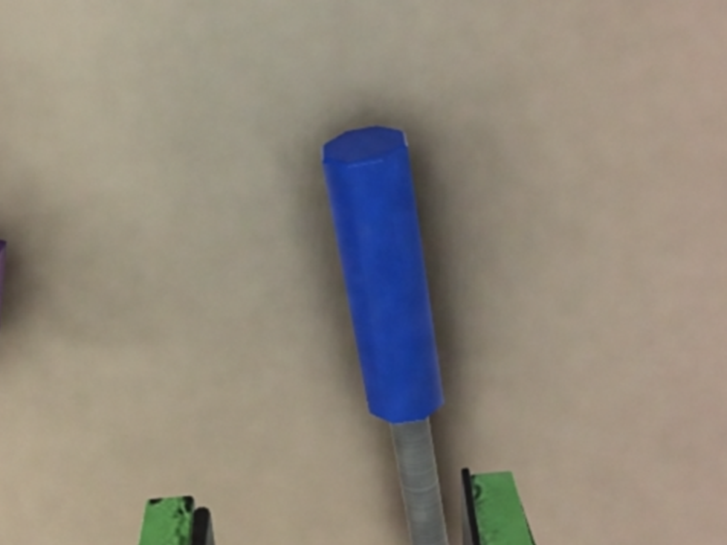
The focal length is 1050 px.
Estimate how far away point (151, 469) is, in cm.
23.8
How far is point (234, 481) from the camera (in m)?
0.238
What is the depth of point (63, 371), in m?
0.228
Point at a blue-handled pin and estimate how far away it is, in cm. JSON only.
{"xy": [384, 168], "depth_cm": 17.9}
